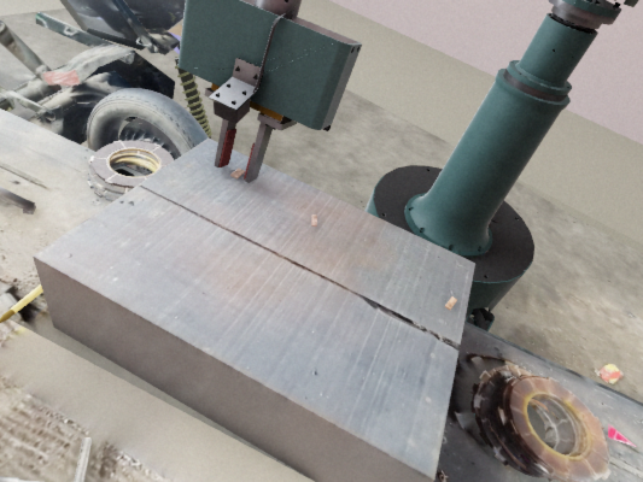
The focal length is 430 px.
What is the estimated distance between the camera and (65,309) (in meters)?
0.35

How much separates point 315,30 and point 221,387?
0.29 meters

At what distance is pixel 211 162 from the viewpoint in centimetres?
45.2

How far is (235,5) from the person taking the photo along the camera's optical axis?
1.146ft

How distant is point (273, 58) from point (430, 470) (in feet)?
1.08

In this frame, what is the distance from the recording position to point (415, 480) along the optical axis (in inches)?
11.18

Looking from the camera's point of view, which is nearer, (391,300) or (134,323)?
(134,323)

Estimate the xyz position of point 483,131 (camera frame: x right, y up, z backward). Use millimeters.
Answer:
(356, 241, -957)

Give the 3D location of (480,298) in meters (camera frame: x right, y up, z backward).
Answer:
(0.407, -0.147, -1.112)

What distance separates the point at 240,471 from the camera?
33.2 cm

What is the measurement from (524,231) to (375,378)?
3.626 ft

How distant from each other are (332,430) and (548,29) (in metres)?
0.87

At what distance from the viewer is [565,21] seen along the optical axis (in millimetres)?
819

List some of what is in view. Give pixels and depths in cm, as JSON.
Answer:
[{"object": "dark block", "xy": [366, 330], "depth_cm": 34.6}, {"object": "grey metal pull handle", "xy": [18, 203], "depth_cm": 44.9}]

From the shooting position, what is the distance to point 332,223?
430 mm

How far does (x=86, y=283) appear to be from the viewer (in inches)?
12.25

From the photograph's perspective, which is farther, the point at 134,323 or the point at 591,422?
the point at 591,422

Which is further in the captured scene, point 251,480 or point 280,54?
point 280,54
